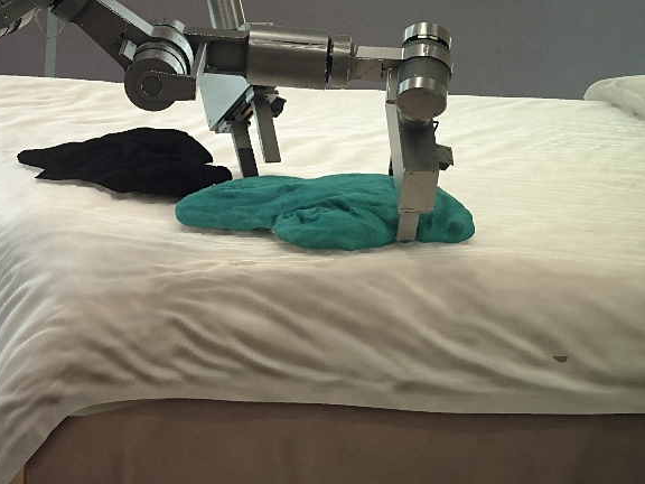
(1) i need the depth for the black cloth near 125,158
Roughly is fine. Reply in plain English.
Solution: The camera is 405 cm from the black cloth near 125,158.
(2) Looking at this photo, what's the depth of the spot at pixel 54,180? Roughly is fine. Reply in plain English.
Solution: Estimated at 403 cm.
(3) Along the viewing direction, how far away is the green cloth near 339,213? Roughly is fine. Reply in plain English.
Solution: It's about 378 cm away.
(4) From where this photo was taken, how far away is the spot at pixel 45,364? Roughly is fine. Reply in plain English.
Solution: Estimated at 350 cm.
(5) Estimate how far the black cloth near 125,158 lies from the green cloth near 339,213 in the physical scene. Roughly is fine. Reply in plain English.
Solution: About 40 cm.
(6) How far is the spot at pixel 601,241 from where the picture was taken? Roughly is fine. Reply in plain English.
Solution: The spot at pixel 601,241 sits about 393 cm away.
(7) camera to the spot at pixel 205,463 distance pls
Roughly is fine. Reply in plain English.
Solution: 357 cm or so.
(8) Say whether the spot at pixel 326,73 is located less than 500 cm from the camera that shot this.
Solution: yes
